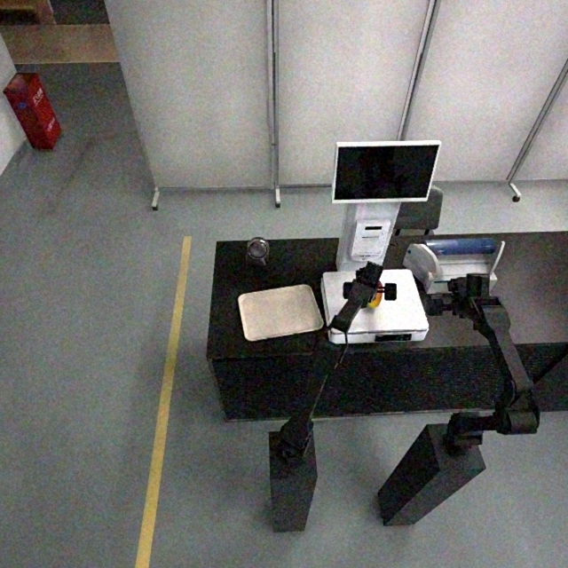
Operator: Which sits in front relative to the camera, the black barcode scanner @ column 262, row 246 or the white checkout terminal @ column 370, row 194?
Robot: The white checkout terminal is in front.
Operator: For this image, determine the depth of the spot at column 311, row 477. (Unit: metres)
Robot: It's roughly 1.2 m from the lens.
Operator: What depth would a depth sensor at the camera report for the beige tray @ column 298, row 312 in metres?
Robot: Somewhere near 1.6 m.
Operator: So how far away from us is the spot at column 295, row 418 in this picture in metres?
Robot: The depth is 1.1 m.
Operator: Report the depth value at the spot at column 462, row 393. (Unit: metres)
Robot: It's 1.8 m away.
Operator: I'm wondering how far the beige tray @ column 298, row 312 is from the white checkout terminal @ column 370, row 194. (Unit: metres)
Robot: My estimate is 0.5 m.
